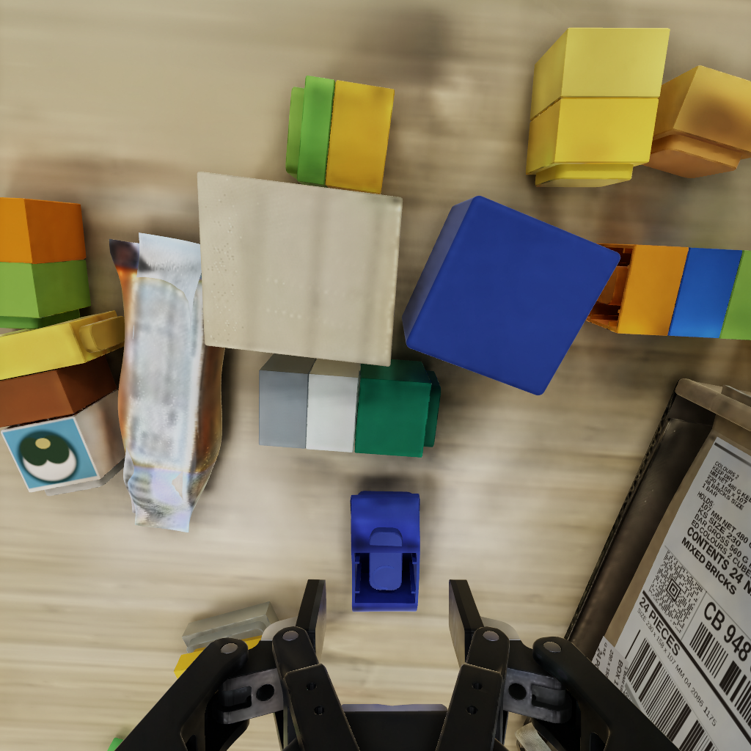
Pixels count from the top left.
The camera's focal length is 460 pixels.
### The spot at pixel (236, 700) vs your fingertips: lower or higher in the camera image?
Lower

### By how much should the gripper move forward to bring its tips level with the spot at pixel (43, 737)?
0.066 m

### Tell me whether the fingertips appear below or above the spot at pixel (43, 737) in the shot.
Above

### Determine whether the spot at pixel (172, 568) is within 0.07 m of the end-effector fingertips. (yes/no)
No

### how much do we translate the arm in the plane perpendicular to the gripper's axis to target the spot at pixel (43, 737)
0.203 m to the left and 0.124 m down

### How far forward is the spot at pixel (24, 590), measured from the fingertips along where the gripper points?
0.041 m

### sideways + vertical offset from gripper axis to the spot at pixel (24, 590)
0.191 m to the left and 0.020 m down

